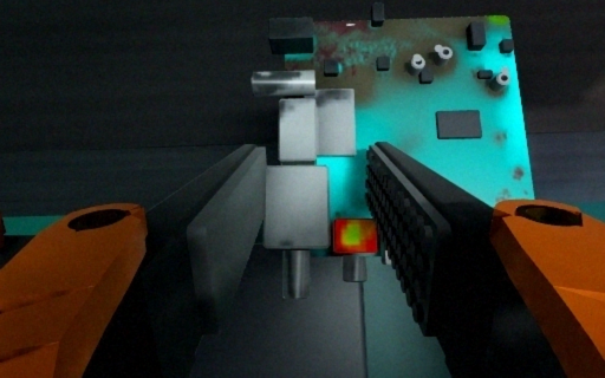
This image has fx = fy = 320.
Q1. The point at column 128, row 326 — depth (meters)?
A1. 0.037 metres

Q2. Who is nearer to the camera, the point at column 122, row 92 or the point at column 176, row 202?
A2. the point at column 176, row 202

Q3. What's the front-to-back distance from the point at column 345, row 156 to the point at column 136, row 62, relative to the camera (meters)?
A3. 0.207 metres

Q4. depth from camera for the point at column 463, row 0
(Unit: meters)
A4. 0.321 metres

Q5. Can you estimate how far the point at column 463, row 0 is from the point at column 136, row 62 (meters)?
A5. 0.331 metres

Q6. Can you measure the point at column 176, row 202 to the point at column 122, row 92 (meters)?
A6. 0.321 metres

